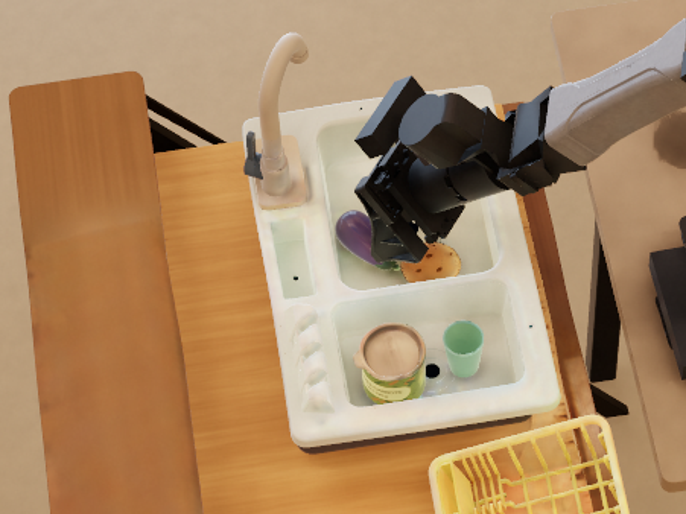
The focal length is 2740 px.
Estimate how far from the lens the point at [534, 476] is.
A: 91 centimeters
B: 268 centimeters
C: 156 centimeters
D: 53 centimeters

B

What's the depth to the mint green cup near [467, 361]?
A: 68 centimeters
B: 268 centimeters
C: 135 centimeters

B

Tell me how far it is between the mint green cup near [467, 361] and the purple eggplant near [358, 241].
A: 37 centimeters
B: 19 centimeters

B

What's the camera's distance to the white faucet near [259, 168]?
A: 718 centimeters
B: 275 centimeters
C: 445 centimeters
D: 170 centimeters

B

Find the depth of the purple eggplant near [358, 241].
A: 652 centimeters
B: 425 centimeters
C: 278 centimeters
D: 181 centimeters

C

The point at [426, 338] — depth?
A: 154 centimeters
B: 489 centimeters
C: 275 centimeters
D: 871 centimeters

C

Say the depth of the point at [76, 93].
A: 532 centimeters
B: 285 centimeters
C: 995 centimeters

B

